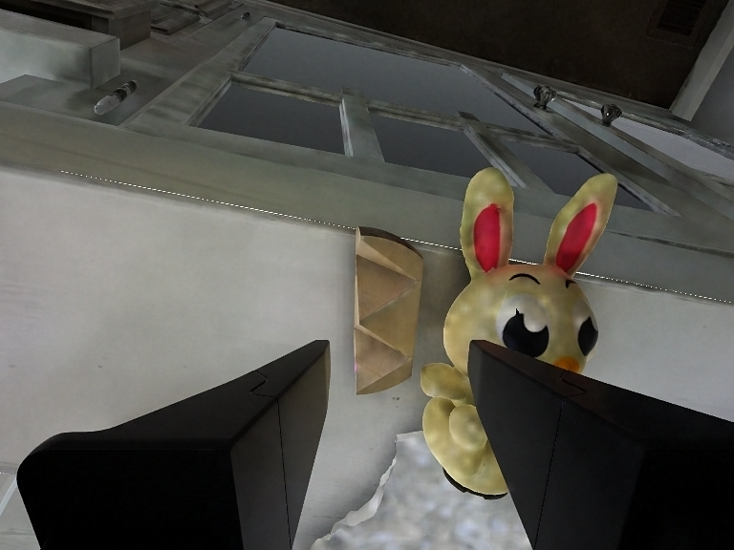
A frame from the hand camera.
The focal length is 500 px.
[INFO] more remote of the light brown angular block at (393,325) and the spot at pixel (321,492): the spot at pixel (321,492)
[INFO] deeper of the spot at pixel (466,126) and the spot at pixel (328,270): the spot at pixel (466,126)
[INFO] the spot at pixel (27,188) vs the spot at pixel (509,10) nearer: the spot at pixel (27,188)
[INFO] depth reading for the spot at pixel (599,258): 236 mm
